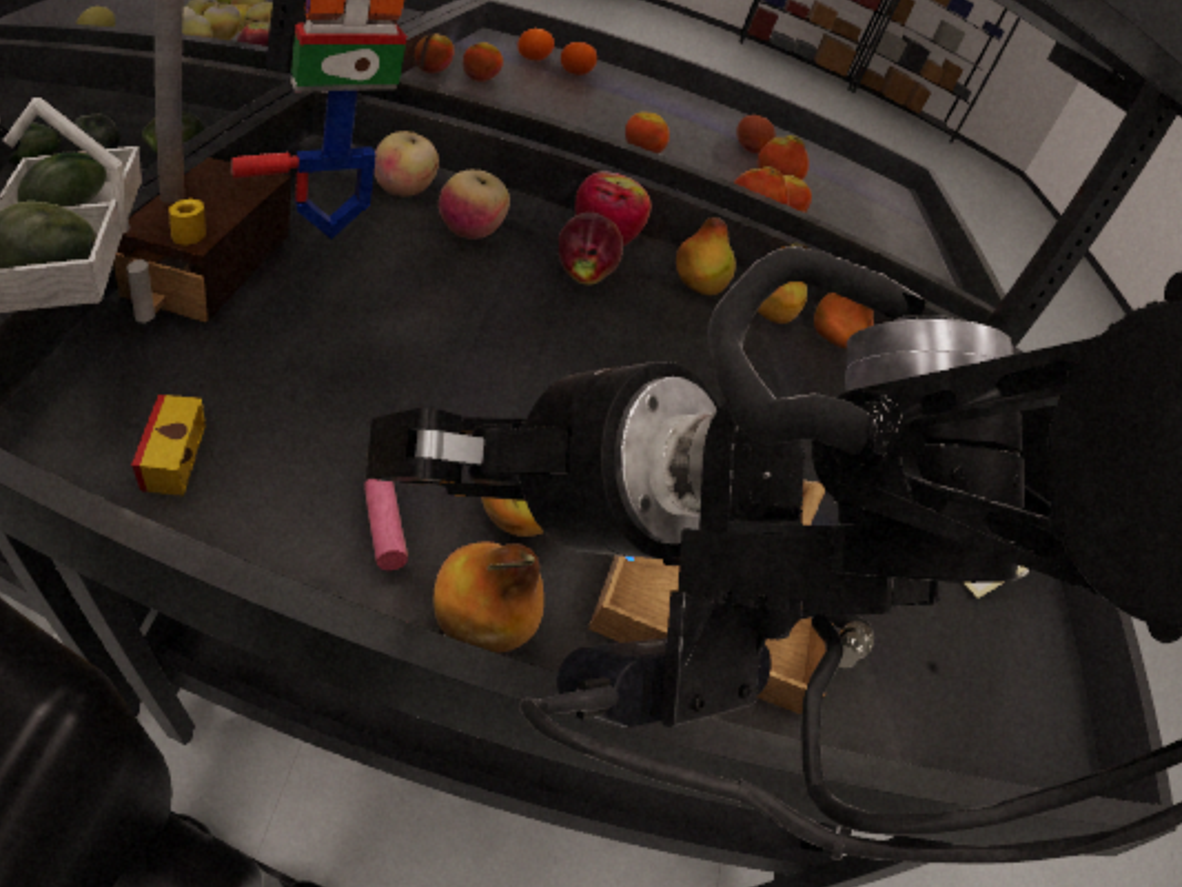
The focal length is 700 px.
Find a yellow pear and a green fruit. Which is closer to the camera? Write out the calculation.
Yellow pear: at (475, 613), depth: about 43.5 cm
Green fruit: at (27, 229), depth: about 36.0 cm
Depths: 36.0 < 43.5
Answer: green fruit
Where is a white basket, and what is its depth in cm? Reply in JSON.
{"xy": [63, 287], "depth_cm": 39.1}
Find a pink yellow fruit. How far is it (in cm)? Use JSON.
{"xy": [475, 196], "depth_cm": 74.2}
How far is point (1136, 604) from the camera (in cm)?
9.3
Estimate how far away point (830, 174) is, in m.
1.37
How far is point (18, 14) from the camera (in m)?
1.08
